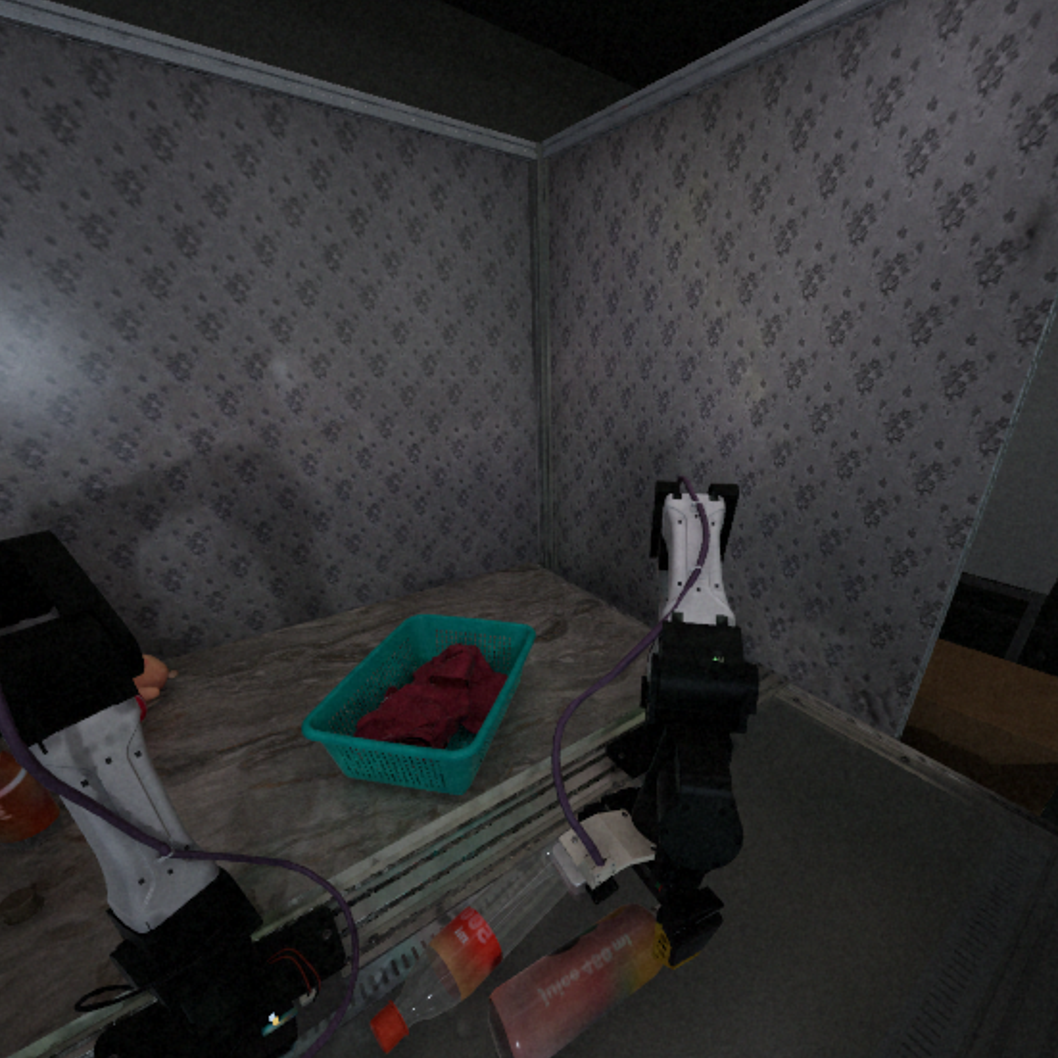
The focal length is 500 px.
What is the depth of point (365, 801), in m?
0.708
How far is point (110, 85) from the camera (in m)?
0.740
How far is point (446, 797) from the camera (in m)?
0.716
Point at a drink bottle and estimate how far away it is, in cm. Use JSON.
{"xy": [582, 997], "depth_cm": 44.6}
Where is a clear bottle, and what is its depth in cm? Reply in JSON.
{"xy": [529, 897], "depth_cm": 52.9}
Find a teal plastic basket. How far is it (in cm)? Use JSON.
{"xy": [463, 757], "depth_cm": 64.4}
